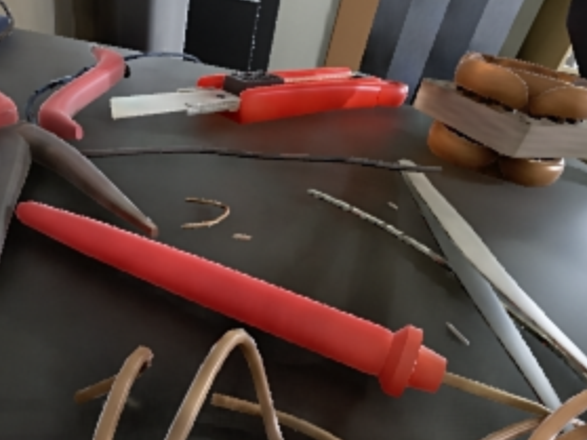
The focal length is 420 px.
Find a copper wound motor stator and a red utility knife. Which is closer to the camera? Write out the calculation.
Copper wound motor stator: at (489, 106), depth: about 18.2 cm
Red utility knife: at (310, 93), depth: about 21.2 cm
Comparison: 18.2 < 21.2
Answer: copper wound motor stator
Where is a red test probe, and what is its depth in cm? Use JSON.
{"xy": [419, 365], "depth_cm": 7.2}
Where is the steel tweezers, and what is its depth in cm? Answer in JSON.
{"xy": [480, 264], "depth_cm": 10.2}
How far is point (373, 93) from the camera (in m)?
0.247
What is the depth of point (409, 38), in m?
0.487
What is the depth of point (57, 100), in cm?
14.0
